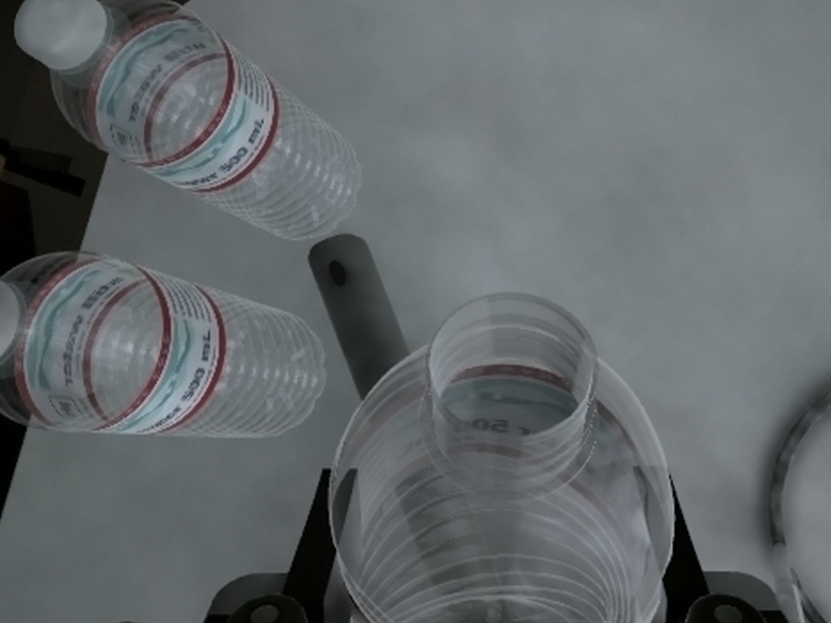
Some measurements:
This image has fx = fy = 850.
Prompt: How wide does the hand have to open to take the water bottle at (152, 88) (centimetres)? Use a full sentence.
Response: The real-world width of the water bottle at (152, 88) is close to 5.9 centimeters.

Prompt: In the actual world, the silver pot at (344, 260) is how far from the water bottle at (152, 88) (centimetres)? Use a full sentence.
Response: A string stretched from the silver pot at (344, 260) to the water bottle at (152, 88) would measure 9.2 centimeters.

Prompt: how far away is the silver pot at (344, 260) from the camera in this shot
Report lengths in centimetres. Use a full sentence.
Response: The silver pot at (344, 260) has a depth from the camera of 32.1 centimeters.

